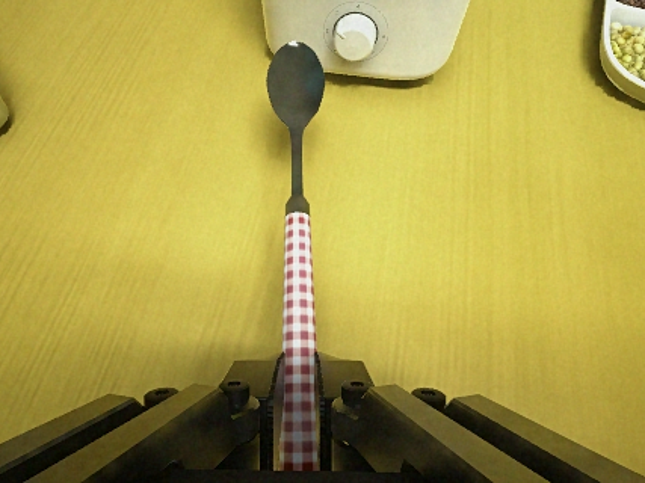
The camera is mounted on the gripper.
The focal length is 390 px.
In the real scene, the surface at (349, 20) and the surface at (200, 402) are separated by 225 mm, point to point.
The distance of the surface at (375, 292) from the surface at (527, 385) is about 85 mm.
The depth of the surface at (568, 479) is 44 mm.
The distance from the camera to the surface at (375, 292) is 211 mm.
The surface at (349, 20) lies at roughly 223 mm from the camera.
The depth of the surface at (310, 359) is 131 mm.
